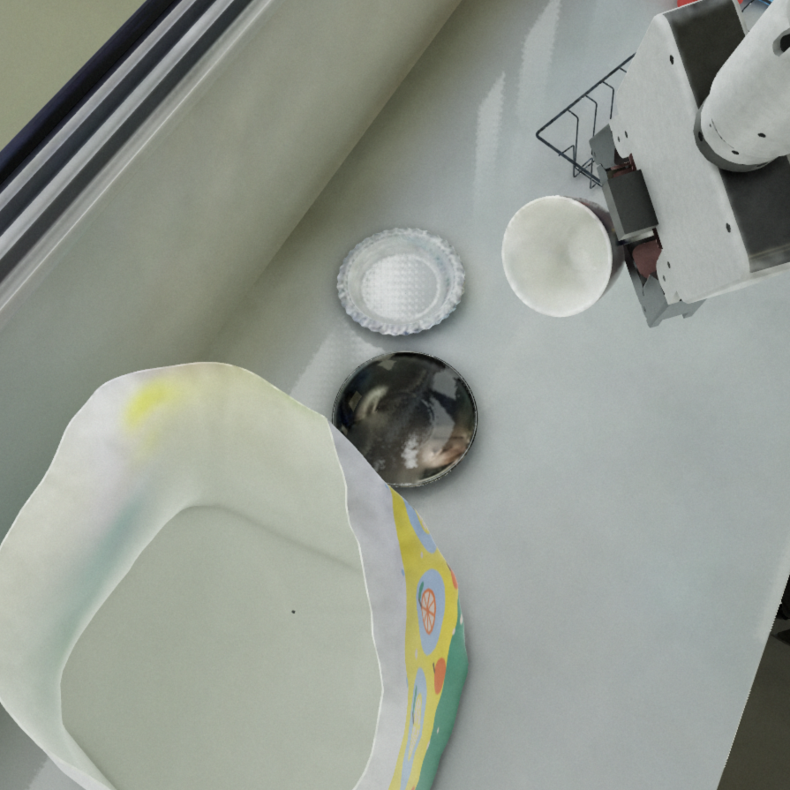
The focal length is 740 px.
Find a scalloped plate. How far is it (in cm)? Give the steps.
Position in the image: (394, 272)
Opposite edges: (338, 281), (465, 281)
Size in the image = 465 - 338 = 127 px
Real size ~ 15.1 cm
Depth = focal length * real size / size in the image = 740 * 15.1 / 127 = 88.0 cm
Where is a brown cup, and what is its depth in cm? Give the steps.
Position in the image: (564, 251)
Opposite edges: (523, 301), (600, 204)
Size in the image = sqrt((600 - 523)**2 + (301 - 204)**2) = 124 px
Real size ~ 10.7 cm
Depth = focal length * real size / size in the image = 740 * 10.7 / 124 = 63.9 cm
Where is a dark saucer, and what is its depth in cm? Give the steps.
Position in the image: (417, 411)
Opposite edges: (363, 362), (457, 466)
Size in the image = sqrt((457 - 363)**2 + (466 - 362)**2) = 140 px
Real size ~ 15.7 cm
Depth = focal length * real size / size in the image = 740 * 15.7 / 140 = 83.0 cm
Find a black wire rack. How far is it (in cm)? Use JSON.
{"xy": [585, 170], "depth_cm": 85.1}
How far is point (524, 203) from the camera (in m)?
0.941
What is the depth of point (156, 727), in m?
0.698
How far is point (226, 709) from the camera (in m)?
0.700
